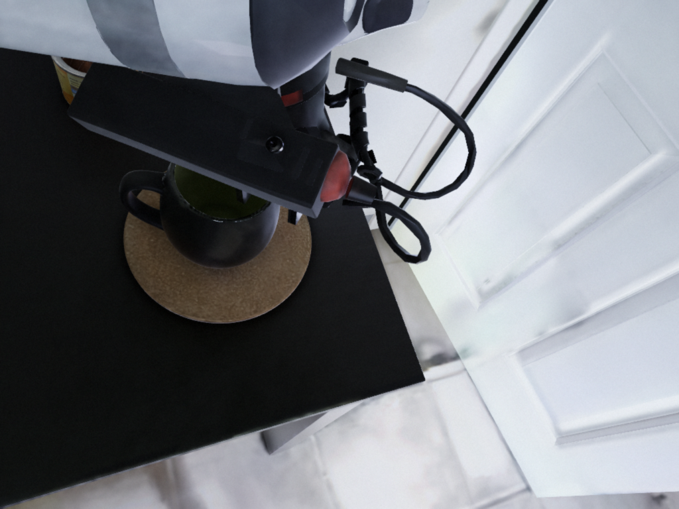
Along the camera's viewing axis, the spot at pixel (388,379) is 53.1 cm out.
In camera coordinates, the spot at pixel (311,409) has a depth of 50.0 cm.
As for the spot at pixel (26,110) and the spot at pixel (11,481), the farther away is the spot at pixel (26,110).
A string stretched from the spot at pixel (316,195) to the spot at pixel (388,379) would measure 32.6 cm.
